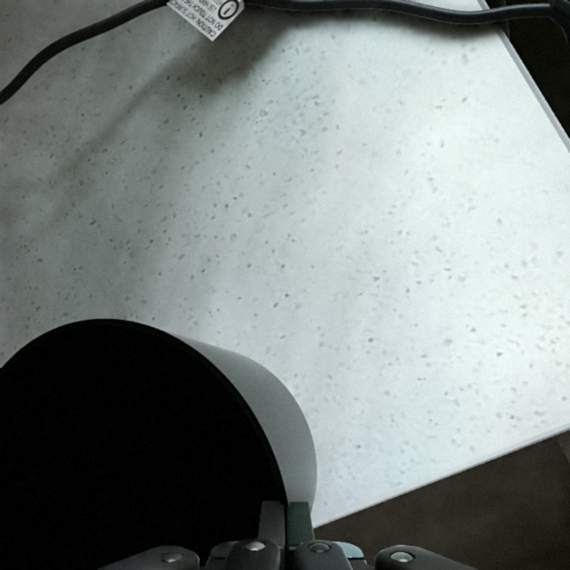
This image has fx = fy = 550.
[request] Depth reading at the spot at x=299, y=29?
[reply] The camera is 36.4cm from the spot at x=299, y=29.
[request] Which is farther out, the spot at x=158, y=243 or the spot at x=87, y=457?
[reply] The farther one is the spot at x=158, y=243.
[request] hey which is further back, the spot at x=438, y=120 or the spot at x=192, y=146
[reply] Looks like the spot at x=192, y=146.
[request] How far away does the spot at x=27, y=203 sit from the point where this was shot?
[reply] The spot at x=27, y=203 sits about 43.8cm away.
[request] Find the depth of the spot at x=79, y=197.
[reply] The spot at x=79, y=197 sits about 42.1cm away.
